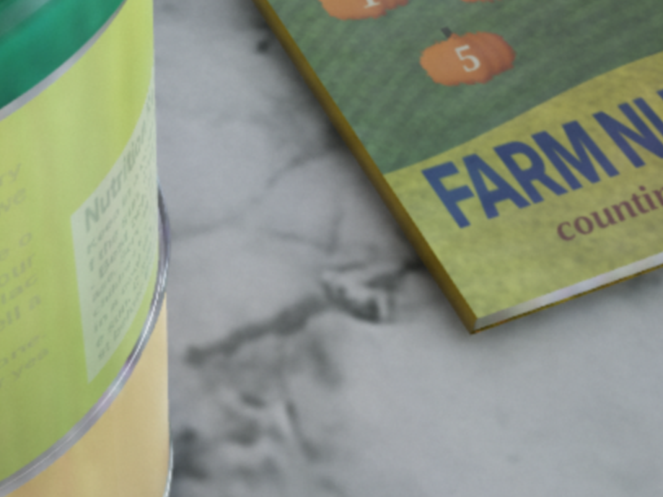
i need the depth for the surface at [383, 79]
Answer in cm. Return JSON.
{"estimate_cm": 27.9}
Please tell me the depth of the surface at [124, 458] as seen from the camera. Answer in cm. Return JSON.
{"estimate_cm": 17.9}
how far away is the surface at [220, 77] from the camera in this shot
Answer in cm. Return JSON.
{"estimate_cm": 28.6}
